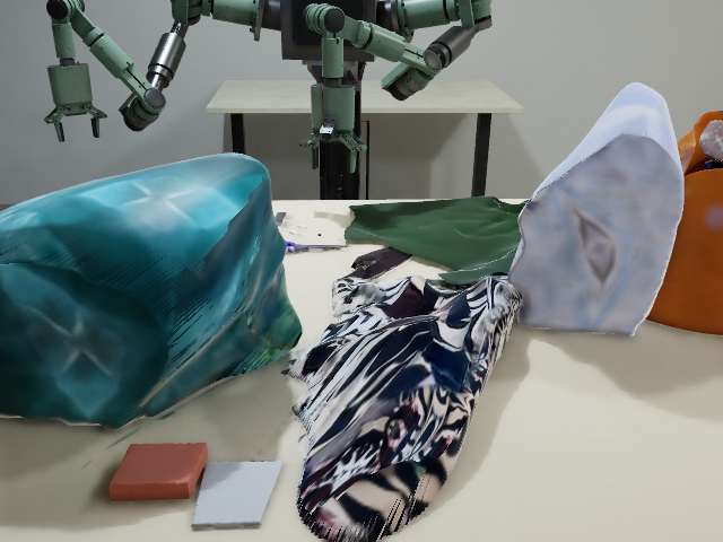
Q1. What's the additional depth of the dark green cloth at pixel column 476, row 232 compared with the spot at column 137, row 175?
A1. 55 cm

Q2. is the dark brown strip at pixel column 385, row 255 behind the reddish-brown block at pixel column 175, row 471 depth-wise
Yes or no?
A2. yes

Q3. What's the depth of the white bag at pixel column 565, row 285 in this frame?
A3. 115 cm

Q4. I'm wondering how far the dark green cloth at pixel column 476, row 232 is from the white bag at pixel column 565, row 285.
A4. 43 cm

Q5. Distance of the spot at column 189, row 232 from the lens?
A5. 91 cm

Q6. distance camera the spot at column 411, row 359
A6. 96 cm

